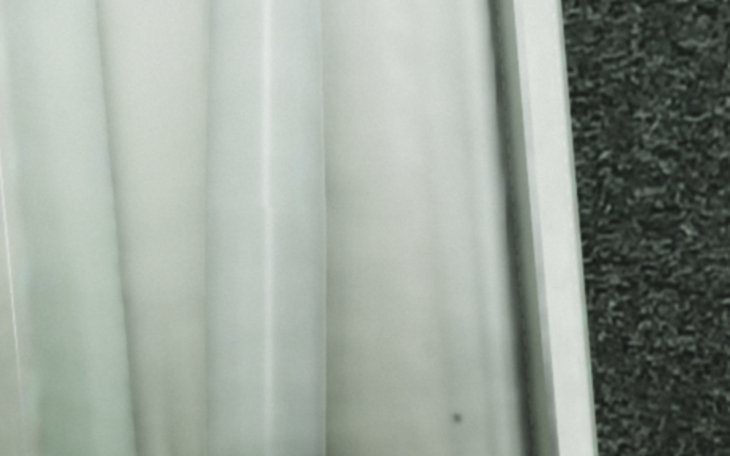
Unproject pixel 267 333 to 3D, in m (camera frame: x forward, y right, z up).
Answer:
(0.139, -0.013, -0.014)

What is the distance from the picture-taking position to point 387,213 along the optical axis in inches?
6.37

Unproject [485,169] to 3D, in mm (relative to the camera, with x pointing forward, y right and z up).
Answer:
(156, 17, 8)

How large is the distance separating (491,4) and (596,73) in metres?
0.669

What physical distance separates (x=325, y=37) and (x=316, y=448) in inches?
2.48

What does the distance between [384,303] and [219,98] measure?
4.2 cm

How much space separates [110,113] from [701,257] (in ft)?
2.179

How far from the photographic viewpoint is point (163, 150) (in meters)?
0.177

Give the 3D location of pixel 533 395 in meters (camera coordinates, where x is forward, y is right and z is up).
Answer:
(0.152, 0.024, -0.024)

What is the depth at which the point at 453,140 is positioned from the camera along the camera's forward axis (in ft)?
0.516

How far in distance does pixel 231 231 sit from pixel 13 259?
0.130 ft

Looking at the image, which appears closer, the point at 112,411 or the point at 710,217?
the point at 112,411

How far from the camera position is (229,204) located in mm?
141

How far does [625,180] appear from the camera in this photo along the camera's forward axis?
0.796 m

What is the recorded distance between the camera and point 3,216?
156 millimetres

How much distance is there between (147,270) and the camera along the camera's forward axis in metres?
0.179

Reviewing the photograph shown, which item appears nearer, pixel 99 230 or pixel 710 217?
pixel 99 230

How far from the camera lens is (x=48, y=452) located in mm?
160

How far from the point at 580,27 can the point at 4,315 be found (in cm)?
69.9

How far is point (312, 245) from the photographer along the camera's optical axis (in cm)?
14.3

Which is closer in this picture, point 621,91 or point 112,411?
point 112,411
